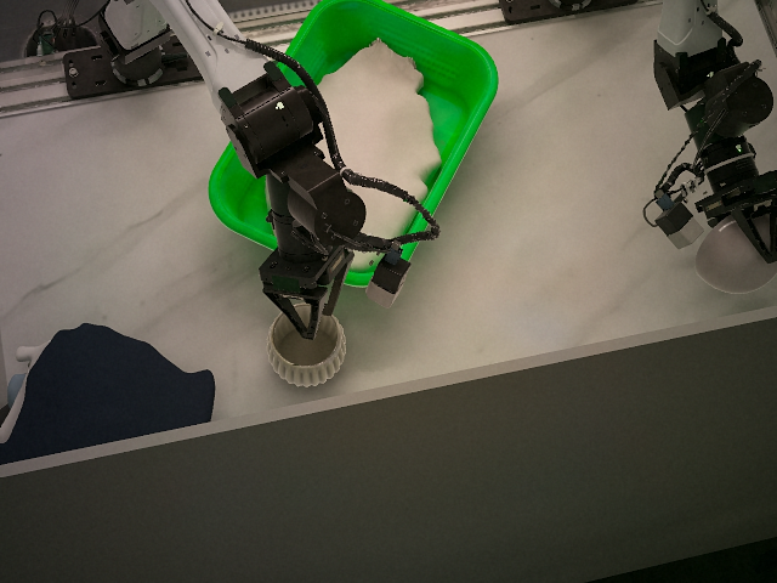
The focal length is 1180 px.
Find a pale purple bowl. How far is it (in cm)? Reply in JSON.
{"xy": [729, 248], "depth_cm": 139.7}
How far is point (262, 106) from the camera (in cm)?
113.0
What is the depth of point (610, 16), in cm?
166.4
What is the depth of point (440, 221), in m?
1.537
